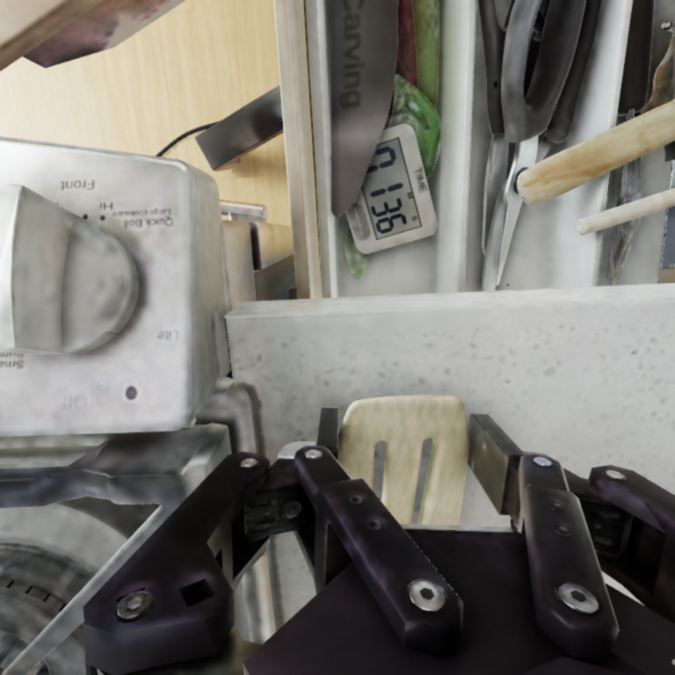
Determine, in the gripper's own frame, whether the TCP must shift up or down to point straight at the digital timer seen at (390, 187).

up

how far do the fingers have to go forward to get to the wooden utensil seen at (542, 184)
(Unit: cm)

11.5

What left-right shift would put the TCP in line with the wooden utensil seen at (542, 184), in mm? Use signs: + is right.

+106

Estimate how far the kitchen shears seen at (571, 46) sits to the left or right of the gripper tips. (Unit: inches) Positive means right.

+4.7

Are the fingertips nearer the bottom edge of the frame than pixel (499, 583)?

no

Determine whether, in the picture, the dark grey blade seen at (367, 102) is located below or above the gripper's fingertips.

above

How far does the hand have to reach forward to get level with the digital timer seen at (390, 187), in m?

0.145

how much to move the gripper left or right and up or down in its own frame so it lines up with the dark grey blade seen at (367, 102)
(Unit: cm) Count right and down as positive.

-0.6, -17.3

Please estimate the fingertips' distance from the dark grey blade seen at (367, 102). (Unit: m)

0.225

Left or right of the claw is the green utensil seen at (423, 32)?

right

